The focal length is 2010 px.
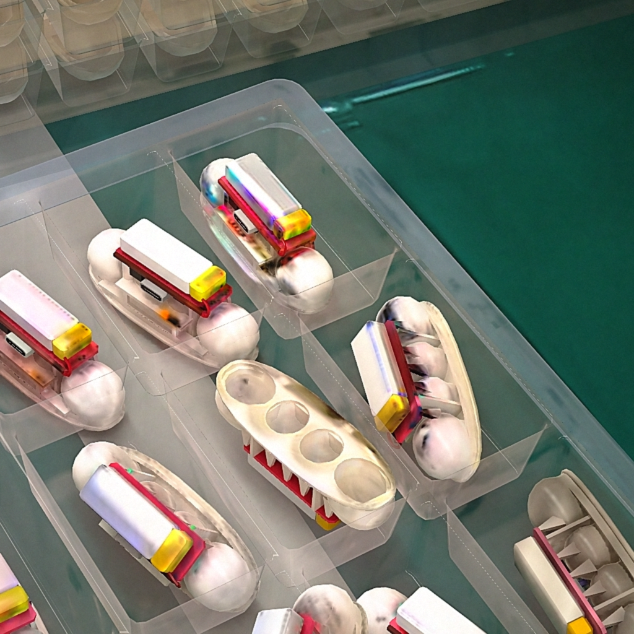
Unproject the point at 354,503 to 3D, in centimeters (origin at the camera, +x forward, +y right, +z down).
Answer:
(49.7, 0.9, 4.6)

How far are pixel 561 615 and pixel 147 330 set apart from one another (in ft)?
0.477

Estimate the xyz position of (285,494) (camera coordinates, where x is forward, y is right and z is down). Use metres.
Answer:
(0.525, -0.008, 0.046)

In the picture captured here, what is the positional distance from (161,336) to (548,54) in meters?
0.177

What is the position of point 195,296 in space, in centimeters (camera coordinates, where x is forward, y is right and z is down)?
(54.4, -3.3, -0.6)

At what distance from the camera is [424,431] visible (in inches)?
20.42

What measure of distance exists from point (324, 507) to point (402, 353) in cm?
4.8

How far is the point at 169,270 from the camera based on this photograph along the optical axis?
1.791 feet

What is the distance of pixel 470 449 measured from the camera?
1.700 ft

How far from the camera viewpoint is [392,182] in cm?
61.1

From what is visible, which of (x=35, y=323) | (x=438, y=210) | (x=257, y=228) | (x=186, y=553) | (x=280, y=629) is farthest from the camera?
(x=438, y=210)

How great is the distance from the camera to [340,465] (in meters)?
0.506

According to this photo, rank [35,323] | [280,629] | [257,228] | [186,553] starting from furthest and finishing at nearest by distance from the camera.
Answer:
[257,228] > [35,323] > [186,553] > [280,629]

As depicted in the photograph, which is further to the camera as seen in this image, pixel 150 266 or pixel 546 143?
pixel 546 143

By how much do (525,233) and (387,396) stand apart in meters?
0.103

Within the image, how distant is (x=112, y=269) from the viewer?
0.563m

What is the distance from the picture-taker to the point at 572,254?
1.958ft

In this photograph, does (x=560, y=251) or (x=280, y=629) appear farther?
(x=560, y=251)

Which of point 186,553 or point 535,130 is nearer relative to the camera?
point 186,553

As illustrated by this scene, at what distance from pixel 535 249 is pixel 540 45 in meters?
0.091

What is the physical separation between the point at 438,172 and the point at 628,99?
73 mm

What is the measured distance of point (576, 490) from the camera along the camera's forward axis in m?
0.509

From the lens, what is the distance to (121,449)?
1.681 ft
